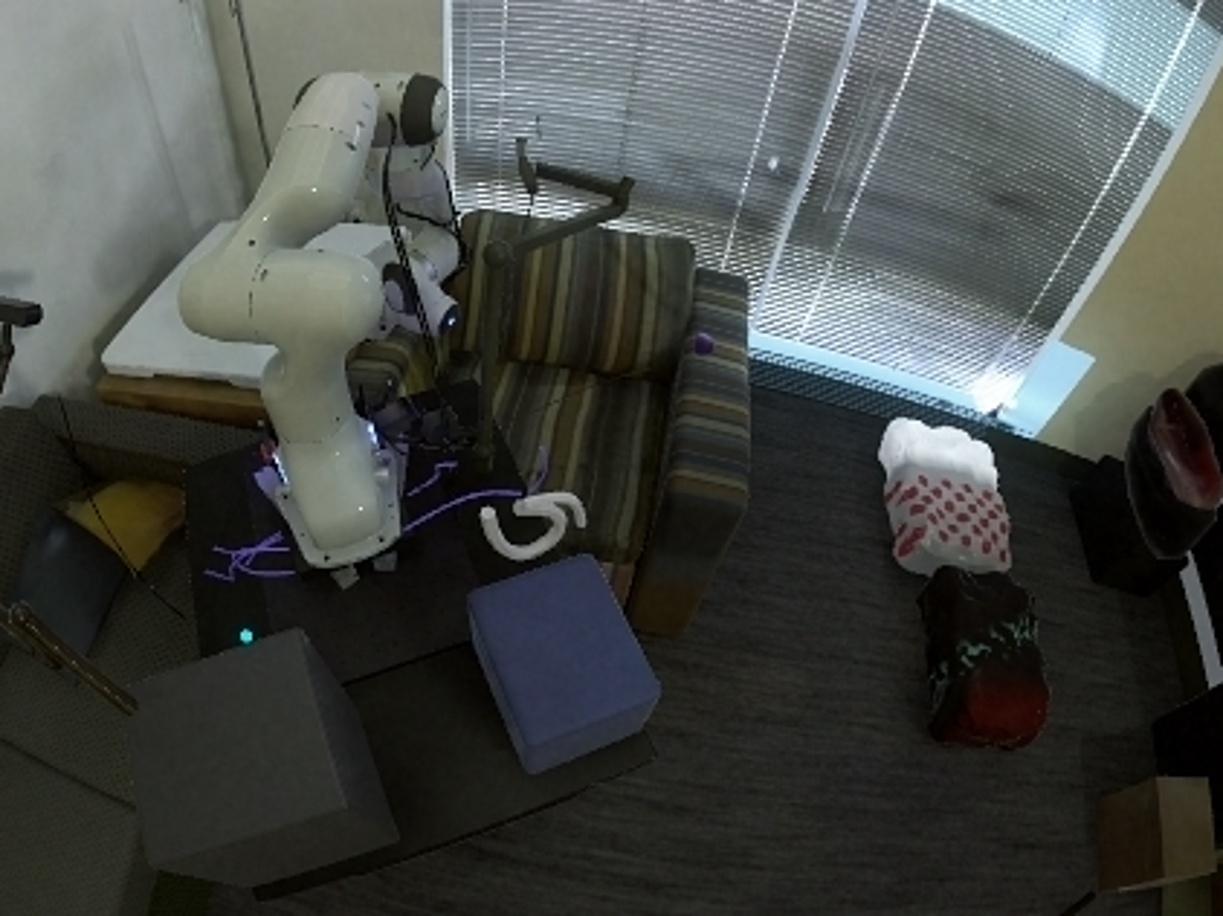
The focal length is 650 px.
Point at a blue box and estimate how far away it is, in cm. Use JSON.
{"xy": [549, 647], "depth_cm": 71.5}
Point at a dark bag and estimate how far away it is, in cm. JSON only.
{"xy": [969, 662], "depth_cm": 153.8}
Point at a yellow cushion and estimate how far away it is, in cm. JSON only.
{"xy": [149, 514], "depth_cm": 111.3}
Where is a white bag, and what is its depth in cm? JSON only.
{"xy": [957, 482], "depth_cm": 186.7}
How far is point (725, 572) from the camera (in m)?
1.849
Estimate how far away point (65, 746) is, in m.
0.948
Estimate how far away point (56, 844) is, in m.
0.853
